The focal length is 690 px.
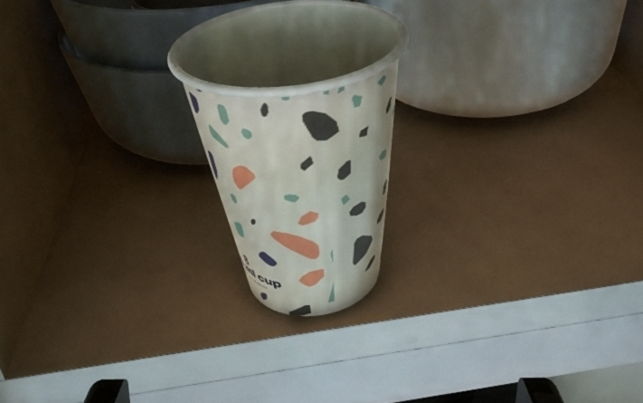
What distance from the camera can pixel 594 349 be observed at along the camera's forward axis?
1.024 ft

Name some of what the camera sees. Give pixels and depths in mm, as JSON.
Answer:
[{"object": "grey white container", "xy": [488, 44], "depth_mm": 374}, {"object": "cup", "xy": [311, 234], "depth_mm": 260}]

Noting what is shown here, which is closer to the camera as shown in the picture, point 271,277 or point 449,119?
point 271,277

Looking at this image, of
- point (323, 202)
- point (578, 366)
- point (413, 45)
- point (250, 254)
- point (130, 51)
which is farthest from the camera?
point (413, 45)

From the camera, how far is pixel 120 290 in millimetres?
315

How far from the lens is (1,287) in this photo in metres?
0.281

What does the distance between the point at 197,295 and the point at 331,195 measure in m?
0.093

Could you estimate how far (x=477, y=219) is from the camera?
1.108 ft

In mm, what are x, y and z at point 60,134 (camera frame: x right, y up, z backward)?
(-147, 38, -385)

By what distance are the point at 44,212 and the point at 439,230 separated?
195 mm

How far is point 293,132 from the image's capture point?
23.0 centimetres

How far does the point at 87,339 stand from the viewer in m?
0.290

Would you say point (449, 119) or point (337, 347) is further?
point (449, 119)

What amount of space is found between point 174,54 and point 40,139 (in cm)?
13.7

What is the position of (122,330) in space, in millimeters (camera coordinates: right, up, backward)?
(-84, -54, -293)

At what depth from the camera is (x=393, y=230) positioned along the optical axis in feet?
1.102

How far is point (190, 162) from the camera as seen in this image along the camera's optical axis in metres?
0.393

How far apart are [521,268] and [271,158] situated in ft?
0.436
